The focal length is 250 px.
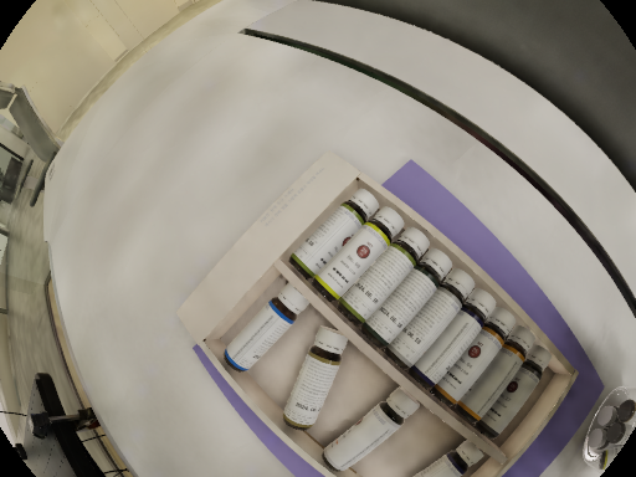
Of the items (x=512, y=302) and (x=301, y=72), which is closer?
(x=512, y=302)

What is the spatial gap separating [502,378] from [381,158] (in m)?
0.207

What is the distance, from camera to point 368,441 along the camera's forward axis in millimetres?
130

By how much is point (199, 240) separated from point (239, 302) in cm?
9.1

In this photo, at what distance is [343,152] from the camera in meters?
0.230

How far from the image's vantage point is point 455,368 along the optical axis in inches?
5.48

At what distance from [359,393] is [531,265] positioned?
18.0 centimetres

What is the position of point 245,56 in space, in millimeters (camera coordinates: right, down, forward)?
(-115, -288, 321)

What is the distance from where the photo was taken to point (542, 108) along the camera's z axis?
207mm

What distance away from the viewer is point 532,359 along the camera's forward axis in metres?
0.127

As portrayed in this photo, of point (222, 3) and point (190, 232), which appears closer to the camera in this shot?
point (190, 232)

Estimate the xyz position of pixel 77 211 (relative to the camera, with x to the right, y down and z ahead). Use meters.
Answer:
(-0.419, -0.047, 0.301)

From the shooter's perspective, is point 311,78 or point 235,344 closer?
point 235,344

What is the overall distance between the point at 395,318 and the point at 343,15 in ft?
1.541

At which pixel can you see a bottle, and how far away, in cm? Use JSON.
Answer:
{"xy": [324, 237], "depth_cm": 17.8}

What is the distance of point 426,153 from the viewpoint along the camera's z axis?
215 millimetres

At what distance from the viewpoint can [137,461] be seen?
0.165 m

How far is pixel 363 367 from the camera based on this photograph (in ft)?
0.553
